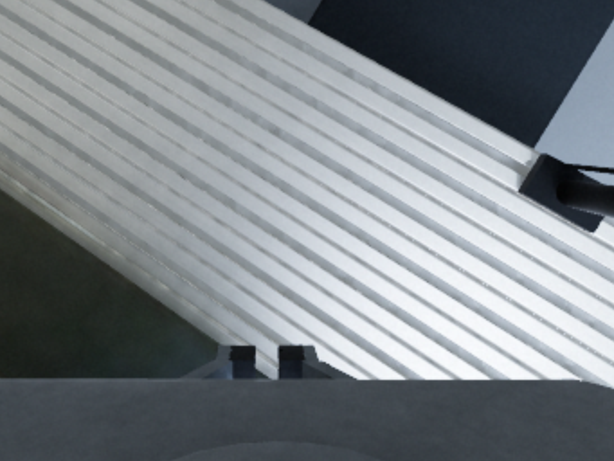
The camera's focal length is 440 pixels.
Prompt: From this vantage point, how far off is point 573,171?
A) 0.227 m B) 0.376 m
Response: B)

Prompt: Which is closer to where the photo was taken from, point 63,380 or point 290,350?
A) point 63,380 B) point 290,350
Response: A)

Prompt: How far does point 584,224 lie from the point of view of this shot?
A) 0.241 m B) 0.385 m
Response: B)

